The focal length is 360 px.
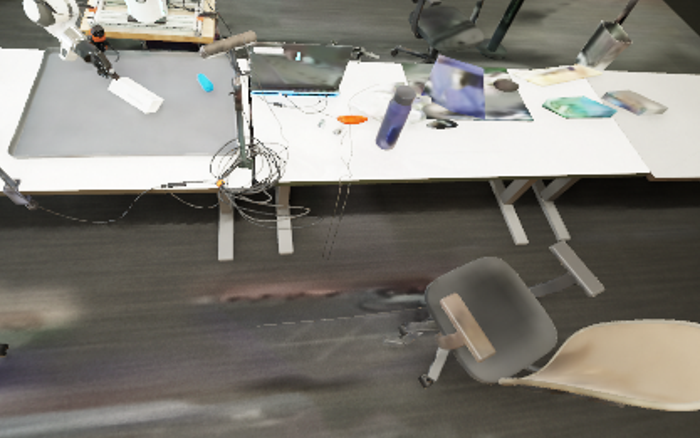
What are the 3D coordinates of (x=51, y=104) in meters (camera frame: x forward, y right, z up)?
(1.359, -1.193, 0.454)

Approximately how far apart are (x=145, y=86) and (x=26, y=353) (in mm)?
1331

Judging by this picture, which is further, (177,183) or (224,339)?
(224,339)

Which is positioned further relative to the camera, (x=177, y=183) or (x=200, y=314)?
(x=200, y=314)

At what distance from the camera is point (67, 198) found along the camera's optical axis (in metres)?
1.937

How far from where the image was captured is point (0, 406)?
1.379 metres

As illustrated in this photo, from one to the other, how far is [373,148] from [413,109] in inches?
11.55

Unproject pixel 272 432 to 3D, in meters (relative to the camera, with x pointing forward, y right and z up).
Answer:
(1.560, -0.354, -0.967)

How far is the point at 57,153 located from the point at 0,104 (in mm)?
357

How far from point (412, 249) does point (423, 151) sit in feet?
2.576

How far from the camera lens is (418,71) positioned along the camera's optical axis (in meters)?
1.913

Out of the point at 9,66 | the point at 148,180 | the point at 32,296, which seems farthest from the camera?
the point at 32,296

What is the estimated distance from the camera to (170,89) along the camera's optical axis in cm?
152.8

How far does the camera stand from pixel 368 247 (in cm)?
217.9

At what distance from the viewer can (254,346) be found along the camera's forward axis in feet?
5.699

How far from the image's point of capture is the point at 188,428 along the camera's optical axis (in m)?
1.494

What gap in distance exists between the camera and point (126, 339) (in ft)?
5.328

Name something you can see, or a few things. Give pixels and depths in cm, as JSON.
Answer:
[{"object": "chair", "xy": [507, 323], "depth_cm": 157.6}]
